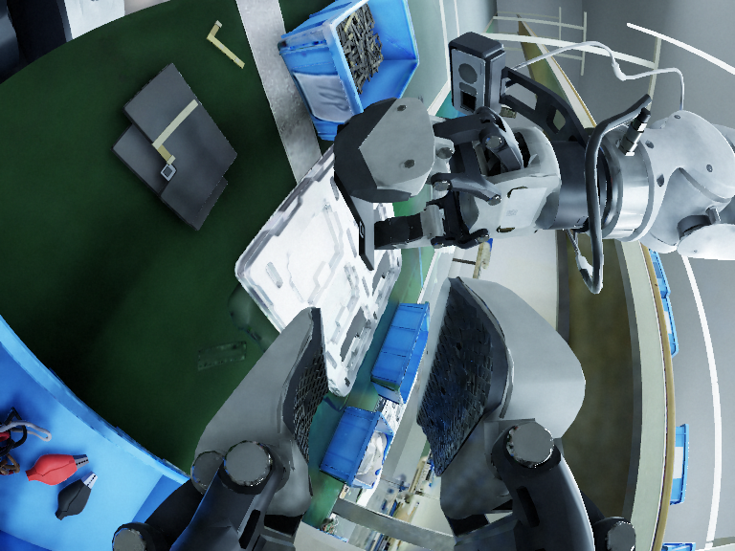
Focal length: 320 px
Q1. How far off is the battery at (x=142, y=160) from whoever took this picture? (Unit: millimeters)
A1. 137 mm.

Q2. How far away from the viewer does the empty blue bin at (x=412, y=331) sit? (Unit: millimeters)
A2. I'd estimate 632 mm.

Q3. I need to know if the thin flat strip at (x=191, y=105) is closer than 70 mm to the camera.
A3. no

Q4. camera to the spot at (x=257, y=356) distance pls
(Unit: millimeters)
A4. That's 275 mm.

